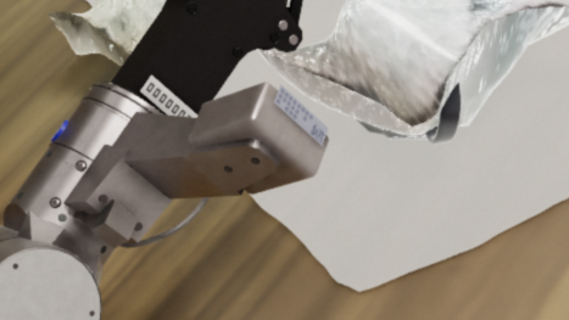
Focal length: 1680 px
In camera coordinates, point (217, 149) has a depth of 76 cm.
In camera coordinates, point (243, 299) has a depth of 104 cm.
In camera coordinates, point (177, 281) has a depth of 105 cm.
